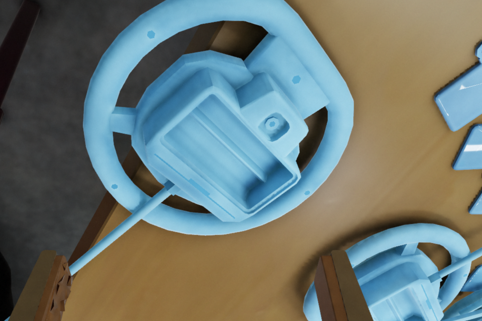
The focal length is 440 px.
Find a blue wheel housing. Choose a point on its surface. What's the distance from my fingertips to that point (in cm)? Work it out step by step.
Where the fingertips would meet: at (194, 267), depth ≈ 13.0 cm
Blue wheel housing: at (187, 130), depth ≈ 16.2 cm
Ahead = object depth - fingertip depth = 16.2 - 13.0 = 3.2 cm
Right of the fingertips ≈ -0.4 cm
Down from the fingertips ≈ -4.7 cm
Total distance = √(ahead² + right² + down²) = √(3.2² + (-0.4)² + (-4.7)²) = 5.7 cm
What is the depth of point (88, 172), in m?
1.078
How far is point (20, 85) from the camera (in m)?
0.911
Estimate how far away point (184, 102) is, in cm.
14.6
